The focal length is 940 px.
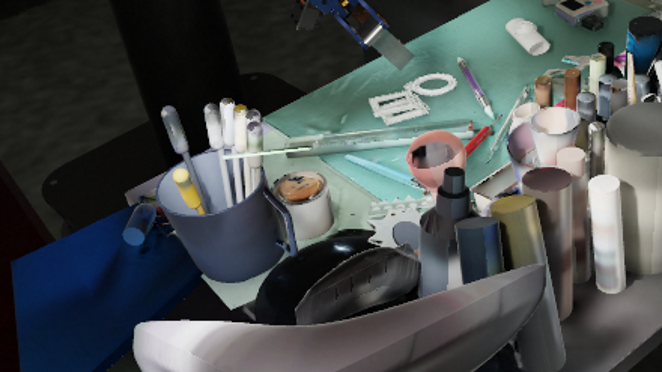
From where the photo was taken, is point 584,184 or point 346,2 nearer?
point 584,184

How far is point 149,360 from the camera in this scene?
2.227ft

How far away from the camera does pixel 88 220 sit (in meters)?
1.571

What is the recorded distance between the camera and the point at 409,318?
60.4 centimetres

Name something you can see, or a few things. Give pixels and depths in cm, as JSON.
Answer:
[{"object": "grey canister", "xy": [659, 181], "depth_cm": 70.7}]

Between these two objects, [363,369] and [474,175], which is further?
[474,175]

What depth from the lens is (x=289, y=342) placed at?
1.995 feet

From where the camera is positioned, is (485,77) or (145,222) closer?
(145,222)

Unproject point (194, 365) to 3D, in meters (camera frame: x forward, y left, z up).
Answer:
(0.629, 0.089, -0.118)

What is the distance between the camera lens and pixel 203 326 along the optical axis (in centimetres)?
66.1

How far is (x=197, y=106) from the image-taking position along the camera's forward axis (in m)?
1.472

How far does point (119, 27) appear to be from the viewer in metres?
1.428

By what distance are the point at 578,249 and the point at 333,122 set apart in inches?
13.87

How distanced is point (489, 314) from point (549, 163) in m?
0.262

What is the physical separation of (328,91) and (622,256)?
1.437 ft

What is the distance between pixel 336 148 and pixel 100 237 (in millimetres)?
243

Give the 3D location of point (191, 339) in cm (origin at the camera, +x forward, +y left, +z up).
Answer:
(64.9, 9.4, -10.4)

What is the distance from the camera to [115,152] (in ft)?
5.636
